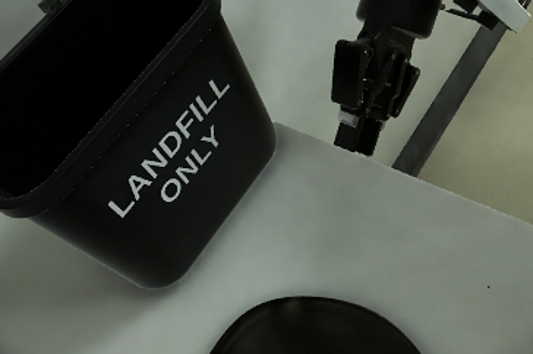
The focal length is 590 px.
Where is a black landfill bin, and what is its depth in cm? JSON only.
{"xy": [125, 180], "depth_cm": 35.9}
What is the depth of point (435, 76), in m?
1.35
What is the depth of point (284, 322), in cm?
38.7
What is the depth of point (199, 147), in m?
0.40
